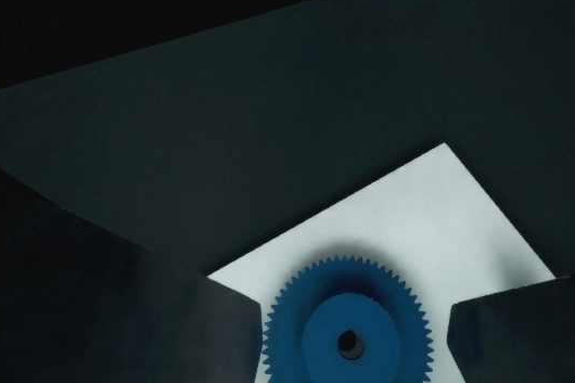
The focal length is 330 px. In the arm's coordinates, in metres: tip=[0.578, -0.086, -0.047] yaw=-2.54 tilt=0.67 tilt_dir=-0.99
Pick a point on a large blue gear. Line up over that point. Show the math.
Large blue gear: pixel (395, 311)
Where the gripper would land: (343, 319)
Gap right in the image ≈ 0.020 m
Gap up in the image ≈ 0.002 m
Image right, in the arm's axes = (cos(yaw), sin(yaw)) = (cos(-2.54), sin(-2.54)) = (-0.824, -0.566)
Image up, in the arm's axes = (-sin(yaw), cos(yaw)) = (0.566, -0.824)
Move = gap right × image right + gap up × image up = 0.020 × (-0.824, -0.566) + 0.002 × (0.566, -0.824) = (-0.015, -0.013) m
New position = tip + move = (0.578, -0.086) + (-0.015, -0.013) = (0.563, -0.099) m
Length of the move = √((-0.015)² + (-0.013)²) = 0.01985 m
Lined up before the move (within 0.02 m)? 0.01985 < 0.02, so yes
